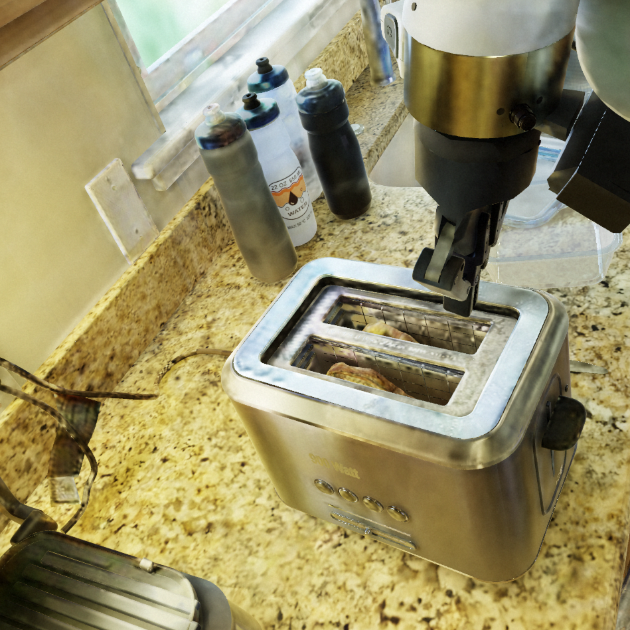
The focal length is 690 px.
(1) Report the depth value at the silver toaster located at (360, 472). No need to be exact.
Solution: The silver toaster located at (360, 472) lies at roughly 0.54 m from the camera.
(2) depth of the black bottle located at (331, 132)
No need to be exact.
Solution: The depth of the black bottle located at (331, 132) is 0.98 m.
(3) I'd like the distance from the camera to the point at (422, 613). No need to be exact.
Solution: The depth at the point at (422, 613) is 0.59 m.
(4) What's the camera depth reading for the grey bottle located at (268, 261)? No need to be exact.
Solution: The image puts the grey bottle located at (268, 261) at a depth of 0.97 m.
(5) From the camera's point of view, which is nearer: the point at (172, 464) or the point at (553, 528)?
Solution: In the comparison between the point at (172, 464) and the point at (553, 528), the closer to the camera is the point at (553, 528).
